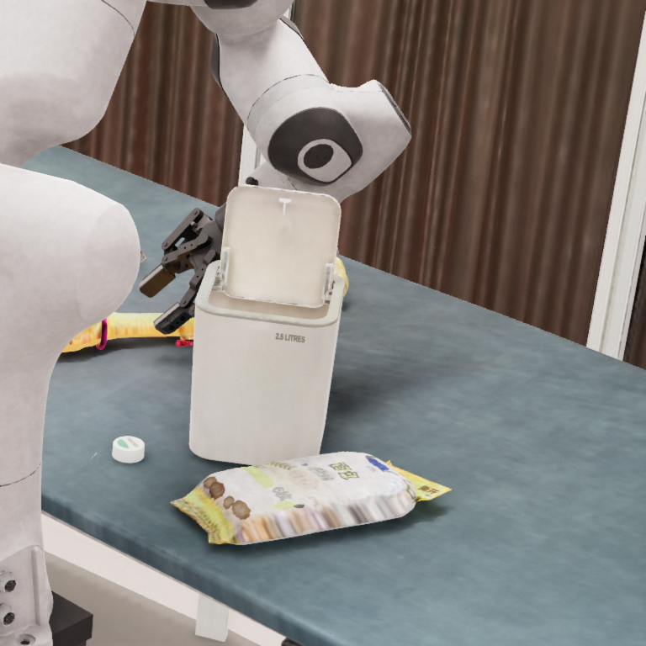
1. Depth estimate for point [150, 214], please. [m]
The range from the camera to point [150, 214] is 2.64 m.
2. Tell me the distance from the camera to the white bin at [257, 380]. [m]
The camera is separated from the white bin at [257, 380] by 2.01 m.
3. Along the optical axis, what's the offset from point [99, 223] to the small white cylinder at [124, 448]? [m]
Measured from the camera, the small white cylinder at [124, 448] sits behind point [99, 223] by 0.48 m.
